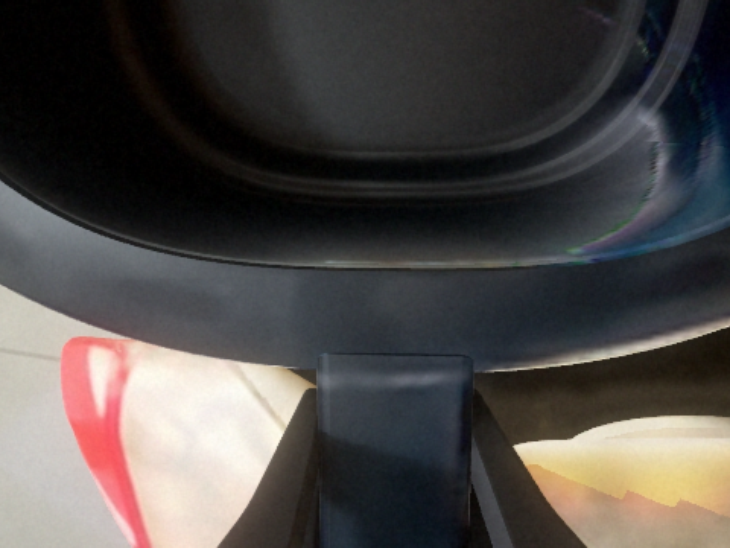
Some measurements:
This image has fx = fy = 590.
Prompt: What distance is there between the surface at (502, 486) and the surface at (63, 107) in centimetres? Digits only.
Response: 11.8

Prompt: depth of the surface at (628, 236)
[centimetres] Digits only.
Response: 10.1

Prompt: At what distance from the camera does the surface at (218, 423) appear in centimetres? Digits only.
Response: 19.3

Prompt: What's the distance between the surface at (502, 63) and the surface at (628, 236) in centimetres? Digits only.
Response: 9.4

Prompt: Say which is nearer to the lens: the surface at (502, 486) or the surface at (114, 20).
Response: surface at (502, 486)

